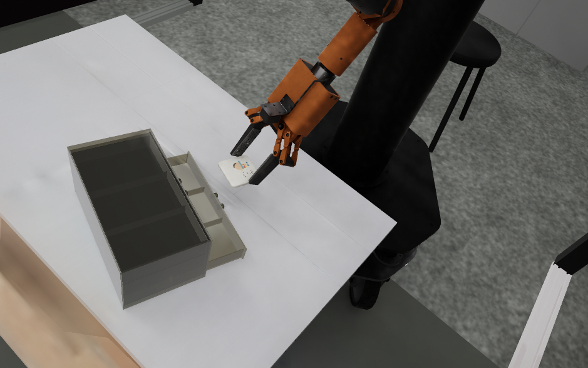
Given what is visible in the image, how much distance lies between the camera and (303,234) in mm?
802

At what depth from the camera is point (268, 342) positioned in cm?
66.3

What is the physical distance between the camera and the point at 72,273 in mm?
656

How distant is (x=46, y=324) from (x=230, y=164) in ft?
1.158

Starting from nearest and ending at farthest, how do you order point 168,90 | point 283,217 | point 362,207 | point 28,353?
point 28,353
point 283,217
point 362,207
point 168,90

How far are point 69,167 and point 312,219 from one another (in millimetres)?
429

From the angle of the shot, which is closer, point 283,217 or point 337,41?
point 337,41

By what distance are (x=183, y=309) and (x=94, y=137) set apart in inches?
14.60

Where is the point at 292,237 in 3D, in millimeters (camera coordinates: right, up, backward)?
(-3, -92, -792)

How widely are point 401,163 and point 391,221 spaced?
448 millimetres

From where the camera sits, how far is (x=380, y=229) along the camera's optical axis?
2.795ft

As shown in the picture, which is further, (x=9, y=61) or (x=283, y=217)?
(x=9, y=61)

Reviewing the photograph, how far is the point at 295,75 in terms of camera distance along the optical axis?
68.9 centimetres

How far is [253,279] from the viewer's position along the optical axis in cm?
72.1

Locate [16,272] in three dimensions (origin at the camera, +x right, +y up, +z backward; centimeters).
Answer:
(-40.2, -12.8, -65.6)

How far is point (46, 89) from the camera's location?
2.849 ft

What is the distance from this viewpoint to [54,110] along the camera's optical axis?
84.1 cm
